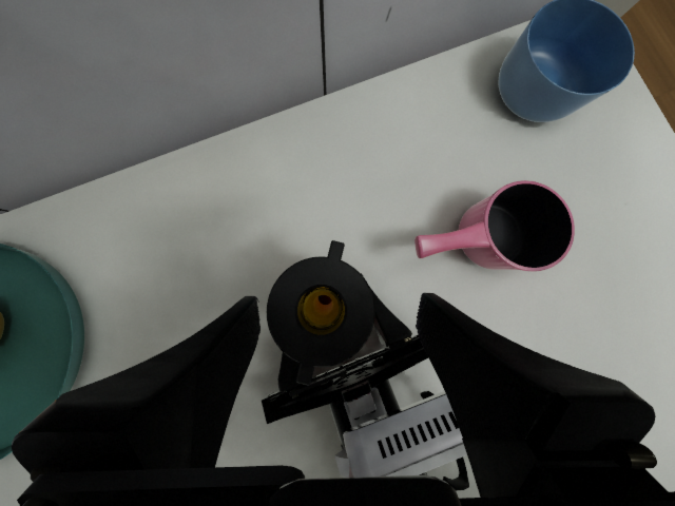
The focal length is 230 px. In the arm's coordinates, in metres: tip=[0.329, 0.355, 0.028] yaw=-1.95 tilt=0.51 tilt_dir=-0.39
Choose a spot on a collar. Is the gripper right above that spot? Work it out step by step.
Collar: pixel (290, 283)
Where the gripper would land: (337, 301)
Gap right in the image ≈ -0.030 m
Gap up in the image ≈ 0.013 m
Image right, in the arm's axes = (cos(yaw), sin(yaw)) = (cos(-1.95), sin(-1.95)) = (-0.370, -0.929)
Image up, in the arm's axes = (-sin(yaw), cos(yaw)) = (0.929, -0.370)
Move = gap right · image right + gap up · image up = -0.030 · (-0.370, -0.929) + 0.013 · (0.929, -0.370) = (0.023, 0.023) m
Goal = tip + move = (0.329, 0.355) + (0.023, 0.023) = (0.352, 0.378) m
Distance to move = √(0.023² + 0.023²) = 0.033 m
Lined up (within 0.02 m)? 0.033 ≥ 0.02, so no
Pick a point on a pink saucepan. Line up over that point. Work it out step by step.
Pink saucepan: pixel (523, 220)
Where the gripper would land: (337, 301)
Gap right in the image ≈ 0.218 m
Gap up in the image ≈ 0.077 m
Image right, in the arm's axes = (cos(yaw), sin(yaw)) = (cos(-1.95), sin(-1.95)) = (-0.370, -0.929)
Image up, in the arm's axes = (-sin(yaw), cos(yaw)) = (0.929, -0.370)
Move = gap right · image right + gap up · image up = 0.218 · (-0.370, -0.929) + 0.077 · (0.929, -0.370) = (-0.009, -0.231) m
Goal = tip + move = (0.329, 0.355) + (-0.009, -0.231) = (0.320, 0.124) m
Distance to move = √((-0.009)² + (-0.231)²) = 0.231 m
Lined up already (within 0.02 m)? 0.231 ≥ 0.02, so no
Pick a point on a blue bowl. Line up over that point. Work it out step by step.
Blue bowl: pixel (560, 57)
Where the gripper would land: (337, 301)
Gap right in the image ≈ 0.283 m
Gap up in the image ≈ 0.284 m
Image right, in the arm's axes = (cos(yaw), sin(yaw)) = (cos(-1.95), sin(-1.95)) = (-0.370, -0.929)
Image up, in the arm's axes = (-sin(yaw), cos(yaw)) = (0.929, -0.370)
Move = gap right · image right + gap up · image up = 0.283 · (-0.370, -0.929) + 0.284 · (0.929, -0.370) = (0.159, -0.368) m
Goal = tip + move = (0.329, 0.355) + (0.159, -0.368) = (0.488, -0.013) m
Distance to move = √(0.159² + (-0.368)²) = 0.401 m
Lined up already (within 0.02 m)? 0.401 ≥ 0.02, so no
